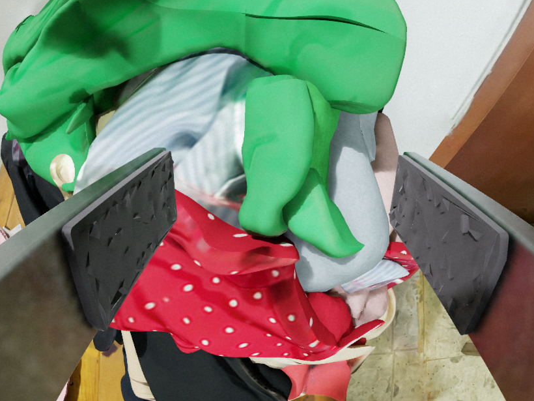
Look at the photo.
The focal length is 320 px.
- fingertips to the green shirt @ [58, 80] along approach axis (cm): 7.2
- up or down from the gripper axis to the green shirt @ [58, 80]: up
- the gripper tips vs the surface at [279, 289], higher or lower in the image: higher
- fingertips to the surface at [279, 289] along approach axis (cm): 5.9
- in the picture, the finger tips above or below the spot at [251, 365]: above
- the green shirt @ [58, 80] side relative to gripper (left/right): left
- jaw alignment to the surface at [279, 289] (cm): left by 0.2 / down by 8.5
